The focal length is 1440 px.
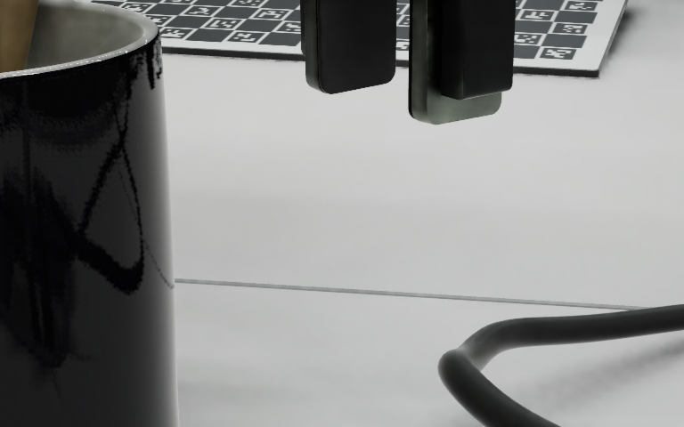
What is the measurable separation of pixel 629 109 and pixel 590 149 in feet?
0.222

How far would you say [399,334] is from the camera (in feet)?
1.245

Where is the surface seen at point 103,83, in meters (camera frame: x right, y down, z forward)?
(-0.041, -0.023, 0.250)

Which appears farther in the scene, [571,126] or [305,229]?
[571,126]

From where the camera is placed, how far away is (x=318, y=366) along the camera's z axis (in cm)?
36.0

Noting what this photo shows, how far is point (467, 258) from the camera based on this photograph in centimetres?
43.5

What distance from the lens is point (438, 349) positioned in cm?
37.0

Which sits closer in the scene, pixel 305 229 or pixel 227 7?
pixel 305 229

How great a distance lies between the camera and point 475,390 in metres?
0.249

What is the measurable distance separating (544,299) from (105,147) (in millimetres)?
182

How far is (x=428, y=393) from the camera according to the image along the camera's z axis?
345 millimetres

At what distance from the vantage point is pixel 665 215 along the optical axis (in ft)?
1.549

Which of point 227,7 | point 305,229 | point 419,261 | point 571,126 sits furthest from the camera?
point 227,7

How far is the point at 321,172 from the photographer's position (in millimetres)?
523

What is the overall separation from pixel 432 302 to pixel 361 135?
180 millimetres

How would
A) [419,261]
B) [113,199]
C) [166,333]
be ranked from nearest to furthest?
[113,199] → [166,333] → [419,261]

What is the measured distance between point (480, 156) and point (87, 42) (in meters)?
0.261

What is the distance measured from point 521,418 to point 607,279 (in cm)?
18.8

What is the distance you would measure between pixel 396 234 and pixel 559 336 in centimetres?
13.1

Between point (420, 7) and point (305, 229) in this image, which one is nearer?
point (420, 7)

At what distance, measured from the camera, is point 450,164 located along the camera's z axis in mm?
532

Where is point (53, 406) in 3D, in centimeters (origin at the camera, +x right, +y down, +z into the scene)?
(-5.2, 3.5, 25.8)

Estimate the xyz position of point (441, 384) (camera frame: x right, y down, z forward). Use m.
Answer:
(0.024, 0.042, 0.350)
